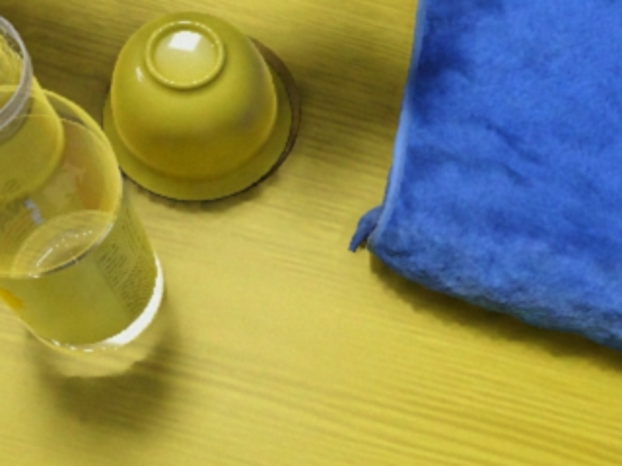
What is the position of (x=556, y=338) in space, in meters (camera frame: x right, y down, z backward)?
(0.114, 0.049, -0.406)

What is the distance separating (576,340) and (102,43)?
0.275 m

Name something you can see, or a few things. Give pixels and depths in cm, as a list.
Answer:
- round coaster (294, 90): 44.9 cm
- yellow teacup bowl (216, 142): 39.9 cm

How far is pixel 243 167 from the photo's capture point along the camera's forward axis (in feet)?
1.389

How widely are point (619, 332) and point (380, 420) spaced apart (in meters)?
0.111

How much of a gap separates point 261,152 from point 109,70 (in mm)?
92

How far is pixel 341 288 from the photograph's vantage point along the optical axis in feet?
1.360

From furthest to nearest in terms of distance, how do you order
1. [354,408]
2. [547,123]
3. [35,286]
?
[547,123] > [354,408] > [35,286]

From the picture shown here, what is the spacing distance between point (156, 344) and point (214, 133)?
0.097m

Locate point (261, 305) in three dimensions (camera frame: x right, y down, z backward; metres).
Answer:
(-0.022, 0.033, -0.411)

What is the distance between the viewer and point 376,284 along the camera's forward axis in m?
0.415

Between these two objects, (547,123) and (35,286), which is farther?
(547,123)

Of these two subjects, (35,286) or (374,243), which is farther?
(374,243)

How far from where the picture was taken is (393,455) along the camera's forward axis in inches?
15.17

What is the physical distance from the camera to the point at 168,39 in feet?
1.298

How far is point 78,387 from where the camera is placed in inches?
15.58

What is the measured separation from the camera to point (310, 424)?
1.281 feet

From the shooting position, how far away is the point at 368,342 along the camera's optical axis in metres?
0.405
